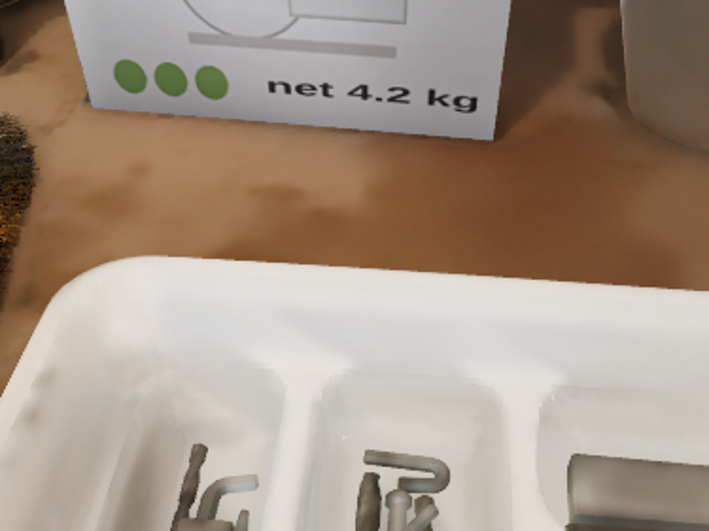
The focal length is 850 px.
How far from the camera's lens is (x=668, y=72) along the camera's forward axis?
0.41 m

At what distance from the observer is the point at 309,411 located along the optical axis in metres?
0.26

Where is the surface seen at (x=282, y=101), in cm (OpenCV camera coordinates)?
(-3.6, -8.1, 43.6)

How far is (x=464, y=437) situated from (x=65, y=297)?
136 mm

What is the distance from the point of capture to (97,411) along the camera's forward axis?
25.2 cm

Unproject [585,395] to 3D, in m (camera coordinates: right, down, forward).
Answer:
(0.074, 0.042, 0.268)

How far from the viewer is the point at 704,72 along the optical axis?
39.7 cm

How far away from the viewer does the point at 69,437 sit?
23.6 centimetres

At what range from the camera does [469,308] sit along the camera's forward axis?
26.1 centimetres

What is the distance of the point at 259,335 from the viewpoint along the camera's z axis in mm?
271

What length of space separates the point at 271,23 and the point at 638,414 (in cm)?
24.9

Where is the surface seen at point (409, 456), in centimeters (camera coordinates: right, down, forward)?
(1.9, 6.5, 28.1)

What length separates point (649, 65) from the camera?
41.4 cm

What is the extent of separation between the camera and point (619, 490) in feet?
0.87

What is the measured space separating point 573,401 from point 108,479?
146mm
